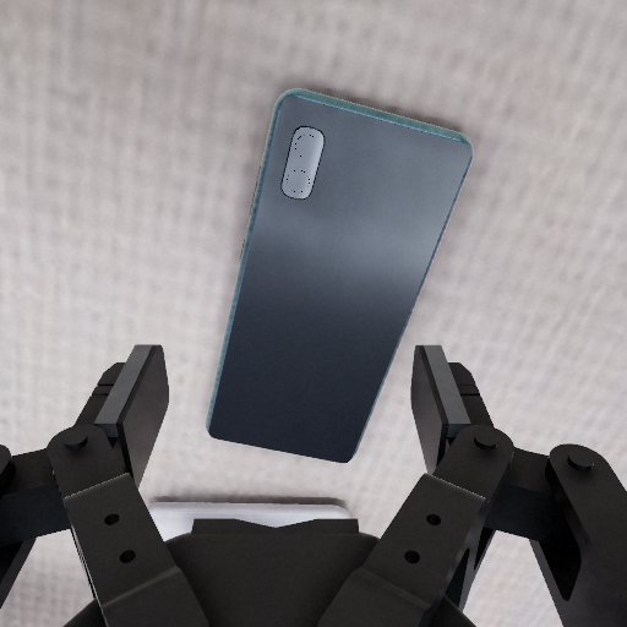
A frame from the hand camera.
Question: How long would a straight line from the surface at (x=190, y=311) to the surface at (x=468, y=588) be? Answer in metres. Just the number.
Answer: 0.168

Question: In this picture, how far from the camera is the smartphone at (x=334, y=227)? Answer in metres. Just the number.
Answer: 0.219

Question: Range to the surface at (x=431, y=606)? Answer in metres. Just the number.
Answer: 0.086

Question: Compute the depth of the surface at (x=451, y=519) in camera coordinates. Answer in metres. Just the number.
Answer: 0.100

